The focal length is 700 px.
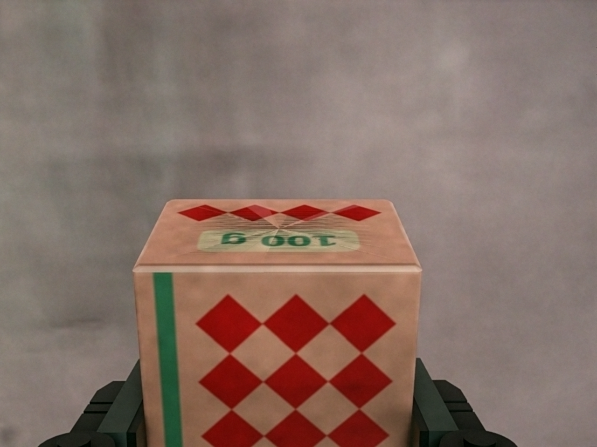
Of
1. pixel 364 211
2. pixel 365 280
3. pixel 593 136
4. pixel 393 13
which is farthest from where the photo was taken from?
pixel 593 136

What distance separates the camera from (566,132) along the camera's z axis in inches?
9.12

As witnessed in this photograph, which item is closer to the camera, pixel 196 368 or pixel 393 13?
pixel 196 368

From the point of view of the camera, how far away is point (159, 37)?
0.213 meters

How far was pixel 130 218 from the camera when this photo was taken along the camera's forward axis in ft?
0.807

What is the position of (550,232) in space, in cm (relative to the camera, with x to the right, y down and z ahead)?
(9.0, 0.3, 25.2)

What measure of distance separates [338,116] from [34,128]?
98 millimetres

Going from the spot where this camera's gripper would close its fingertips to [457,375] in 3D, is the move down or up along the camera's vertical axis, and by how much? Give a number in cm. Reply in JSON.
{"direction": "down", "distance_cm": 2.3}

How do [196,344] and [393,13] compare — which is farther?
[393,13]

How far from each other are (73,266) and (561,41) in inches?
7.15

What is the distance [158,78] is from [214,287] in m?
0.124

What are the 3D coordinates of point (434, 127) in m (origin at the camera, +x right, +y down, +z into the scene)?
(0.044, -0.031, 0.230)

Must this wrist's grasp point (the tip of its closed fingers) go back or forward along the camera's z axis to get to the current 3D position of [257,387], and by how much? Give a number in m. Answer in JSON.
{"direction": "back", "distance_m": 0.031}

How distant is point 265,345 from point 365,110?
12.6 centimetres

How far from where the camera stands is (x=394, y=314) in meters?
0.116

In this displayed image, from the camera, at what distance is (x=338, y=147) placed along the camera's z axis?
0.765ft

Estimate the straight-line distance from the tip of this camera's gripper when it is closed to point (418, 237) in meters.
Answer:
0.117

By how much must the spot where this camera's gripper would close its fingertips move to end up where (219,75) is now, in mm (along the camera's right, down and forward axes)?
(-21, -86, 69)

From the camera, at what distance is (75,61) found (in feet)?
0.710

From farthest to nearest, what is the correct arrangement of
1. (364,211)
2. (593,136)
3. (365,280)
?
(593,136)
(364,211)
(365,280)

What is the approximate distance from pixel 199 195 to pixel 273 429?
0.131 metres

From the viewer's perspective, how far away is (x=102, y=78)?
0.219 metres

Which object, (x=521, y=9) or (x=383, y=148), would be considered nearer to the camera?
(x=521, y=9)

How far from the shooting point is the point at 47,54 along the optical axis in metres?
0.215

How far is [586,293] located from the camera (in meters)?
0.267

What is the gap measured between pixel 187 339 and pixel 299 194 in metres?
0.130

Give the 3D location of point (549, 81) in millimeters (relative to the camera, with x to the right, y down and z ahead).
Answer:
(79, -45, 222)
